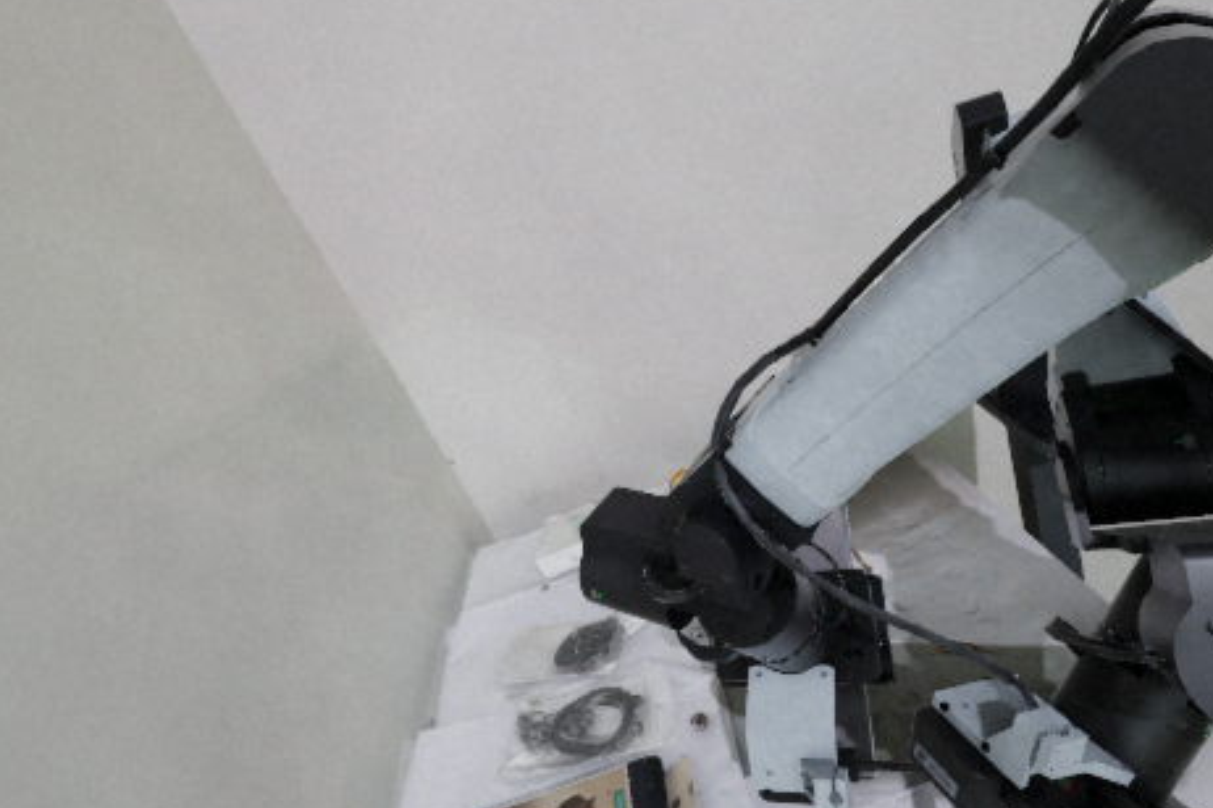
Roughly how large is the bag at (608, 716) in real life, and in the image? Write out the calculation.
Actual size: about 13.8 cm
Edges: (512, 740), (671, 702)
Size in the image = sqrt((671 - 512)^2 + (740 - 702)^2) = 163 px
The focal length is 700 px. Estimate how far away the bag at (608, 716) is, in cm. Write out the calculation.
Distance from the camera = focal length * actual size / size in the image = 700 * 13.8 / 163 = 59.3 cm
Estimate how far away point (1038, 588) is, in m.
0.560
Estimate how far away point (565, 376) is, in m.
0.968
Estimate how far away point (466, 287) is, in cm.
91.7
